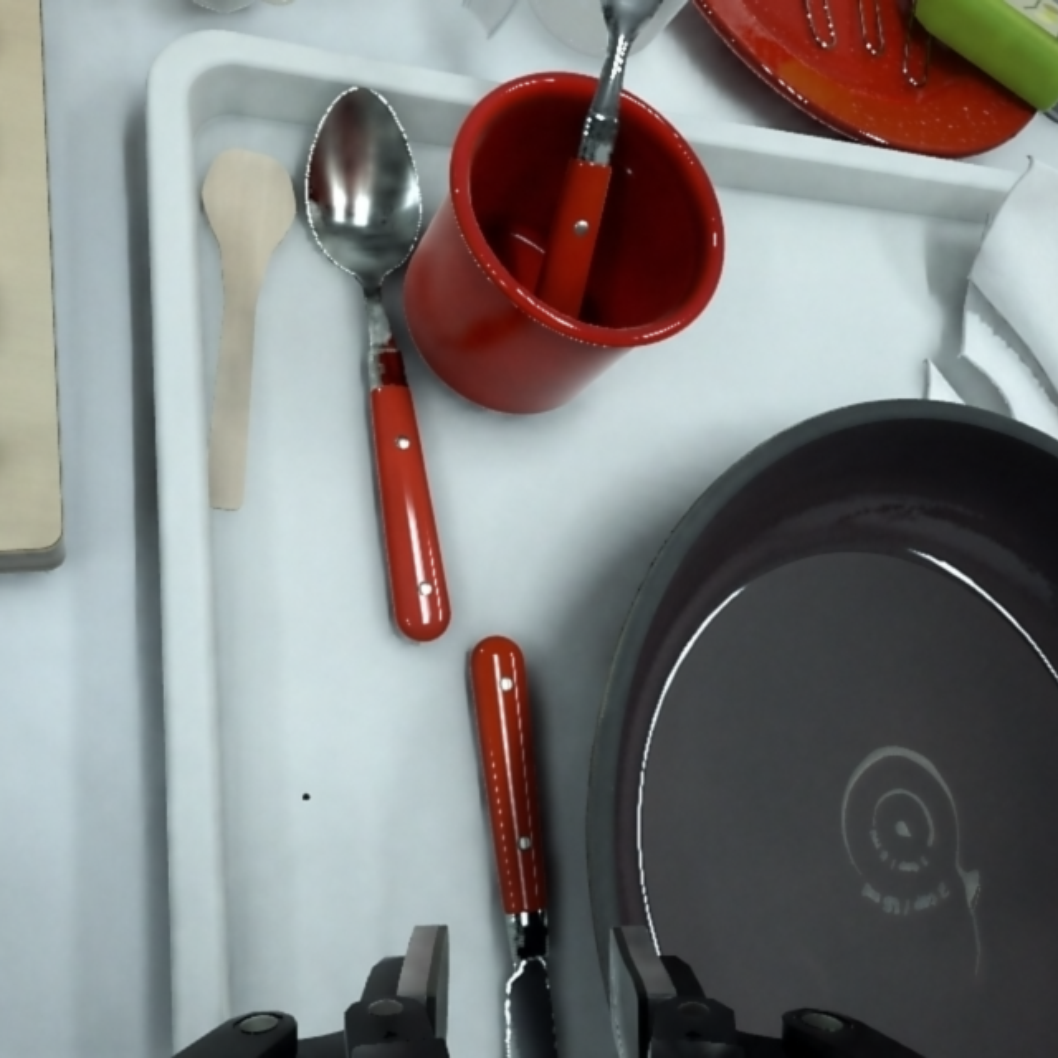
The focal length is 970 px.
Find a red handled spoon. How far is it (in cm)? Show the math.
Pixel: (377, 169)
Opposite edges: (351, 89), (412, 639)
Apparent span = √((412 − 351)² + (639 − 89)²) = 553 px
True span ≈ 19.3 cm
Distance = focal length × true span ÷ apparent span = 970 × 19.3 ÷ 553 = 33.9 cm
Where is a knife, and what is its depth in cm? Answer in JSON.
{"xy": [511, 710], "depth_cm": 31.6}
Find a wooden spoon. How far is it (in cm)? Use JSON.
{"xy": [253, 200], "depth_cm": 33.9}
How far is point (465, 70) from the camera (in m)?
0.40
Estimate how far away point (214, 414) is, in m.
0.32
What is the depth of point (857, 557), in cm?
39.4
